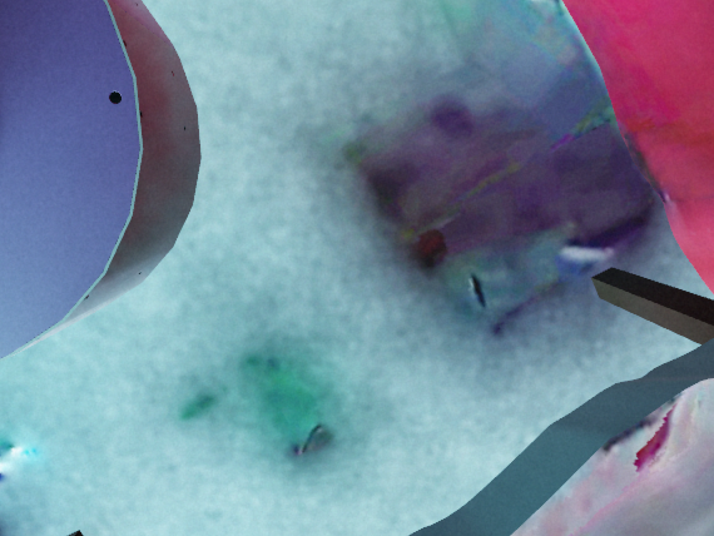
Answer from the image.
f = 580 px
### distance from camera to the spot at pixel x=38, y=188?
Approximately 62.0 centimetres

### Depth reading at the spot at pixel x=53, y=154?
Approximately 61.5 centimetres

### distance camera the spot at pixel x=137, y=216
Approximately 64.2 centimetres

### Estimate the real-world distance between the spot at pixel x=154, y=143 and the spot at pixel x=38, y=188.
Approximately 12.5 centimetres

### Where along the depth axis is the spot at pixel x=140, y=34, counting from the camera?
Approximately 67.6 centimetres

